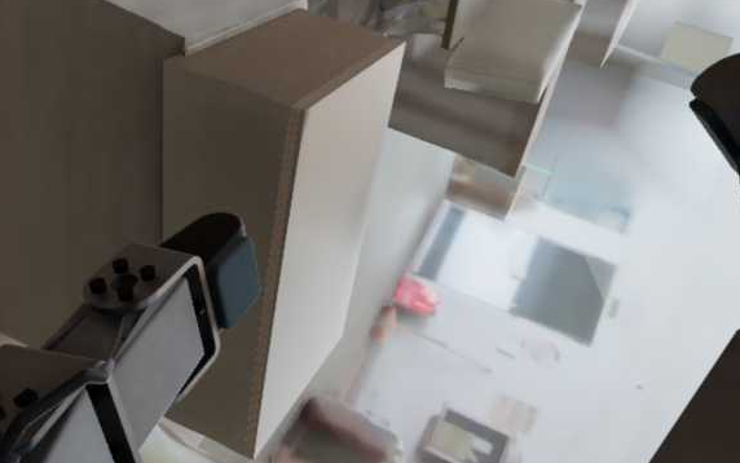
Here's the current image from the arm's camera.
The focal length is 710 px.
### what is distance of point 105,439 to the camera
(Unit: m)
0.16 meters.

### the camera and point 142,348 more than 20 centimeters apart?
No.

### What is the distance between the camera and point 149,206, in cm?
51 centimeters.

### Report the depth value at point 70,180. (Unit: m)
0.54 meters.

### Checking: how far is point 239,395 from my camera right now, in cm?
55 centimeters.

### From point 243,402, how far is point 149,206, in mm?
167 millimeters.

